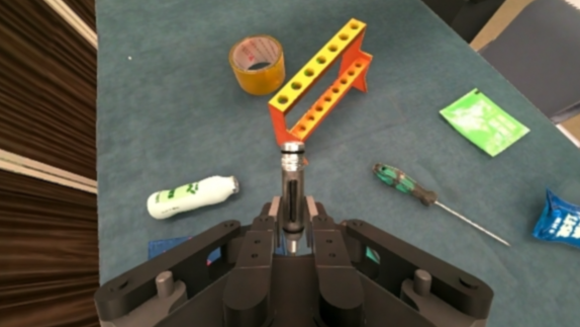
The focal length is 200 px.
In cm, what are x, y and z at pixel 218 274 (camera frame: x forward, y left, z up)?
(9.5, 3.5, -5.5)

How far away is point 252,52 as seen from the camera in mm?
368

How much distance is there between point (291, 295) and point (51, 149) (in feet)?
3.143

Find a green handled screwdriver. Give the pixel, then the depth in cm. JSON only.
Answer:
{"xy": [398, 178], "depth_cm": 26.1}

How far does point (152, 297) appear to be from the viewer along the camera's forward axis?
68mm

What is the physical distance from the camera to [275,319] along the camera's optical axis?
0.175ft

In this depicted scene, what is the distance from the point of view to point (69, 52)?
712 mm

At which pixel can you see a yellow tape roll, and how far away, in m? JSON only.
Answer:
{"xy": [245, 57], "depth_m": 0.366}

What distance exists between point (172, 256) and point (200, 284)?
0.061 feet

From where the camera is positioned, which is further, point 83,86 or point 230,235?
point 83,86

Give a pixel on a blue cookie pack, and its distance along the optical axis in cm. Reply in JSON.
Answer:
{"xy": [564, 215], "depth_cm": 22.5}

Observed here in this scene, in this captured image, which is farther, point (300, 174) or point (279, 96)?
point (279, 96)

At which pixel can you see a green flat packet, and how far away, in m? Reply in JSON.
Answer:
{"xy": [488, 118], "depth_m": 0.303}

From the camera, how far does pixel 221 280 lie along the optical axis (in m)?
0.068

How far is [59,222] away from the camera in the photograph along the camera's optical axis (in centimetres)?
59.1

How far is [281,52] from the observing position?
328mm

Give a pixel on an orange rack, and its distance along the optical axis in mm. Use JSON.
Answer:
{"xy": [349, 43], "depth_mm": 253}

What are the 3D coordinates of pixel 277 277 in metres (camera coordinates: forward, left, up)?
(0.068, 0.004, -0.041)

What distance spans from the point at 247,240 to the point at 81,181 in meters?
0.967

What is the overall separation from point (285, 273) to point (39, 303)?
754 mm

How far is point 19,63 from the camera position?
1.904ft
